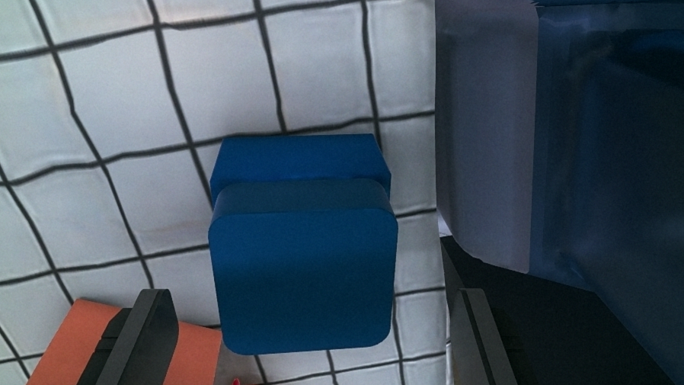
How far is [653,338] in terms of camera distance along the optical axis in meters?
0.313

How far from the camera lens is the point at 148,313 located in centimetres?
12.8

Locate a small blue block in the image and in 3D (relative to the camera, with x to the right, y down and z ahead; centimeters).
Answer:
[276, 282], at (-2.1, 2.9, 15.3)

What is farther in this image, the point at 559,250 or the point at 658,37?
the point at 559,250

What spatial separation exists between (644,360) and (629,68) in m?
0.284

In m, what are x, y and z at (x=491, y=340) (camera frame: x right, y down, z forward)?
(0.038, 0.038, 0.122)

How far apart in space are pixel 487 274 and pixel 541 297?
0.064 m

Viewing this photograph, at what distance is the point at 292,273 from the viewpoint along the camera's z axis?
0.152m

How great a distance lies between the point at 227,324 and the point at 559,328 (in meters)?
0.418

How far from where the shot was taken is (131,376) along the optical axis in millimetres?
114

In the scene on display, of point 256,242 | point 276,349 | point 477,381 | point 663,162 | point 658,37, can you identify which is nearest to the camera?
point 477,381

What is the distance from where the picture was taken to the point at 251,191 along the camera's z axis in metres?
0.152

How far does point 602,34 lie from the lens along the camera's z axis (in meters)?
0.324

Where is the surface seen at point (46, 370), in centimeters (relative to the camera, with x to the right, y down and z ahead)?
(-11.4, 6.9, 18.3)

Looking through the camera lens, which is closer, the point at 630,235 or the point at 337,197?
the point at 337,197

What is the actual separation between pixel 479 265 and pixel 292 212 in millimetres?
477

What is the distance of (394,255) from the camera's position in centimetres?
15.3

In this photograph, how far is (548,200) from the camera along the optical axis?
1.339ft
